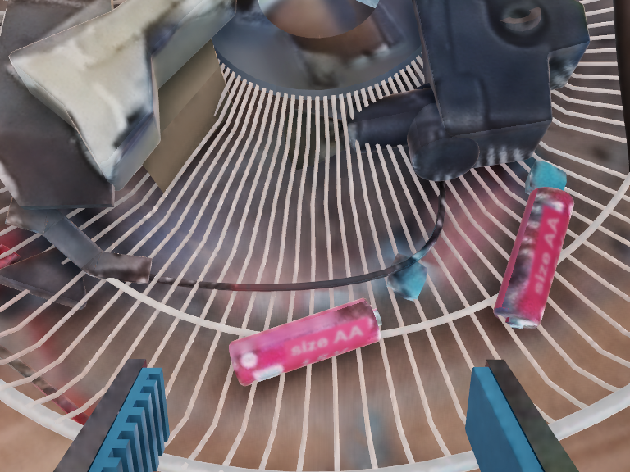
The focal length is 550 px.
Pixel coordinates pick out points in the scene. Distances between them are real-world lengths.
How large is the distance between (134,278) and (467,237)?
11.2cm

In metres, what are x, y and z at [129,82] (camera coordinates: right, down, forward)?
(-0.053, -0.044, 0.156)

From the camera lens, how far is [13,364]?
166 mm

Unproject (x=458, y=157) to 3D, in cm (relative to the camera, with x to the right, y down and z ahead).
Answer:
(4.7, -2.5, 17.8)

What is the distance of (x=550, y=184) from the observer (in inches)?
7.21

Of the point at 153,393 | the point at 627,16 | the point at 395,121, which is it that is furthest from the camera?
the point at 395,121

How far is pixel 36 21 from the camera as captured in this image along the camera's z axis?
175 mm

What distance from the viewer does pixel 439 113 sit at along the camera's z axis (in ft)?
0.579

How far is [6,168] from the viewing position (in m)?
0.162

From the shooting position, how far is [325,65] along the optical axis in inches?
7.44

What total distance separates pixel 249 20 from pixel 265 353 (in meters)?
0.119

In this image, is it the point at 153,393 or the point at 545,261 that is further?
the point at 545,261

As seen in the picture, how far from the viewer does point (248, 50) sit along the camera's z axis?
19.3cm

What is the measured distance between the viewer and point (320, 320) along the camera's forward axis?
0.163m

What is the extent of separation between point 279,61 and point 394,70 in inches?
1.57

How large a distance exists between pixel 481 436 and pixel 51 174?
13.7cm

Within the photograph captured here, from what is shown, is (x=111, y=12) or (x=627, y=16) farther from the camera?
(x=111, y=12)
